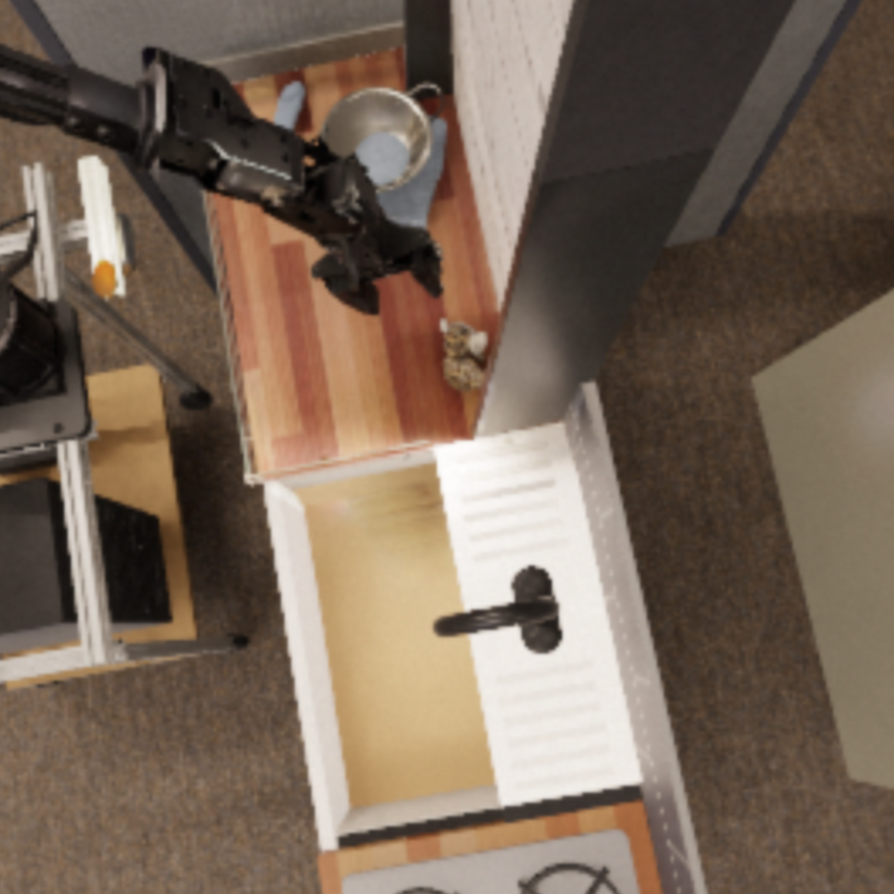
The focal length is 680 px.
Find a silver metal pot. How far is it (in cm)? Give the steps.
Pixel: (353, 123)
Edges: (351, 91), (426, 156)
Apparent size = √((426 - 351)² + (156 - 91)²) = 99 px
True size ≈ 8.5 cm
Distance from the camera = focal length × true size / apparent size = 680 × 8.5 / 99 = 58.4 cm
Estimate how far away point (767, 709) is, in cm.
106.9
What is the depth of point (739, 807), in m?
1.057
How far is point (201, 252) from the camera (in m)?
0.928
